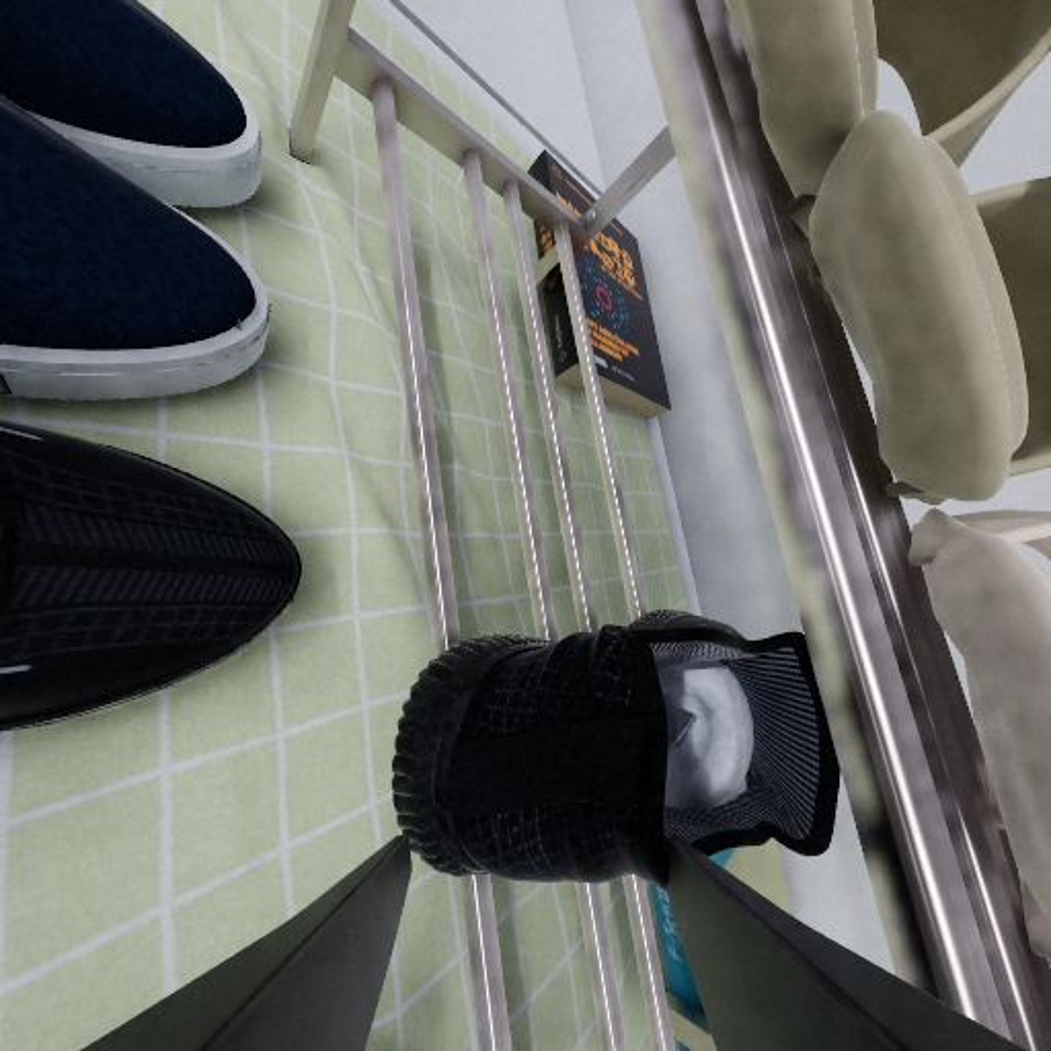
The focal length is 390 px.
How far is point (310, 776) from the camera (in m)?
0.182
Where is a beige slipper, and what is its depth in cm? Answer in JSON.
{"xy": [943, 255], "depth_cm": 6.4}
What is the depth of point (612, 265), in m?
0.453
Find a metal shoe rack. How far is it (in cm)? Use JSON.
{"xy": [854, 567], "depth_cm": 6.7}
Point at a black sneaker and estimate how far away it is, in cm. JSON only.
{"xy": [668, 698], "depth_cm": 17.4}
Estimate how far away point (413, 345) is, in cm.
19.0
